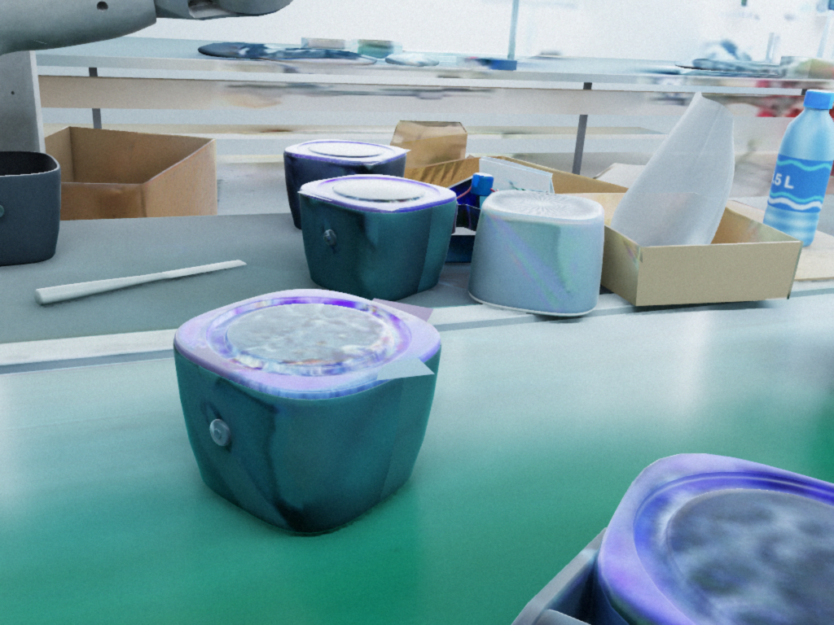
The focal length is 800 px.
[request] Set the gripper width for the light gray rounded container located at (539, 269): how wide is it? In centimetres, please.
[reply] 13.2
[request] Please estimate how far the light gray rounded container located at (539, 269) lies from the dark green container located at (362, 255). In centimetres, please.
[reply] 17.9
[request] How far back from the lens is the dark green container located at (362, 255)? In centimetres, please.
[reply] 79.3
